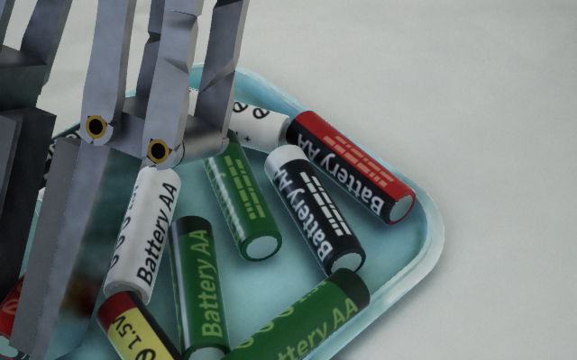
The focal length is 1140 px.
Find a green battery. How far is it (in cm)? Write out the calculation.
Pixel: (196, 315)
Opposite edges: (174, 292), (220, 285)
Size in pixels = √((220 - 174)² + (292 - 285)²) = 47 px
Real size ≈ 1.4 cm
Depth = focal length × real size / size in pixels = 1140 × 1.4 / 47 = 34.0 cm
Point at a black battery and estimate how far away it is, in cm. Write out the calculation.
Pixel: (315, 200)
Opposite edges: (294, 222), (333, 200)
Size in pixels = √((333 - 294)² + (222 - 200)²) = 45 px
Real size ≈ 1.4 cm
Depth = focal length × real size / size in pixels = 1140 × 1.4 / 45 = 35.5 cm
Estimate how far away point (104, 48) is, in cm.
28.2
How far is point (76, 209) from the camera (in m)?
0.298
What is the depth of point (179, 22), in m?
0.274
